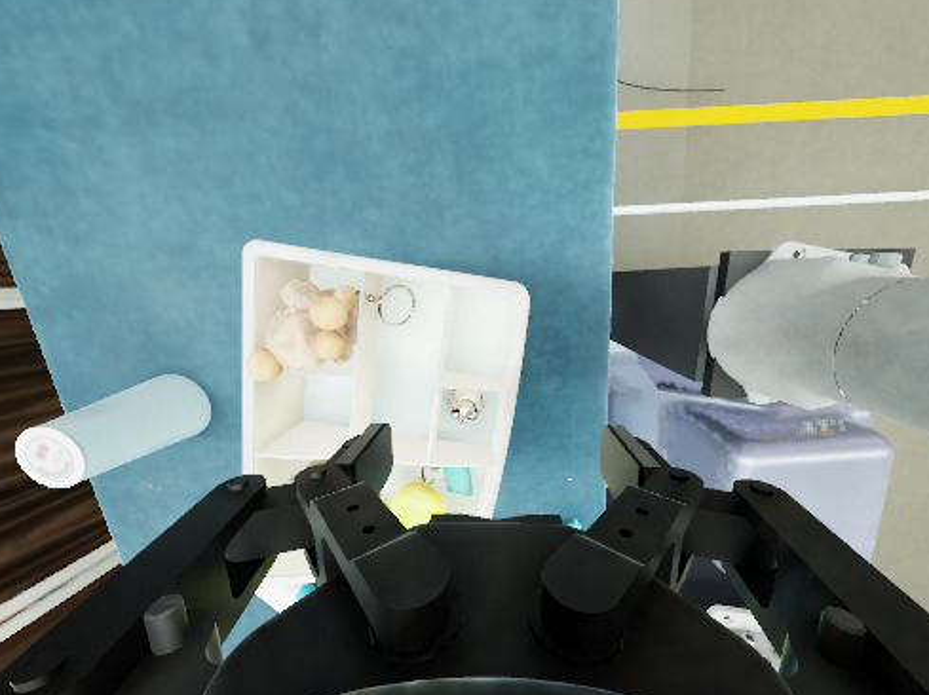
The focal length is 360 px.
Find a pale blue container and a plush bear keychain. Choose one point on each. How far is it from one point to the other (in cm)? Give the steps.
Pale blue container: pixel (162, 411), depth ≈ 39.5 cm
Plush bear keychain: pixel (329, 314), depth ≈ 18.2 cm
Difference in the image plane ≈ 28.9 cm
Depth difference = 39.5 - 18.2 = 21.3 cm
Straight-line distance = √(difference in the image plane² + depth difference²) = √(28.9² + 21.3²) = 35.9 cm
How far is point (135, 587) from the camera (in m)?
0.063
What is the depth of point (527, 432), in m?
0.462
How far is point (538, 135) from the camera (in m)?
0.380
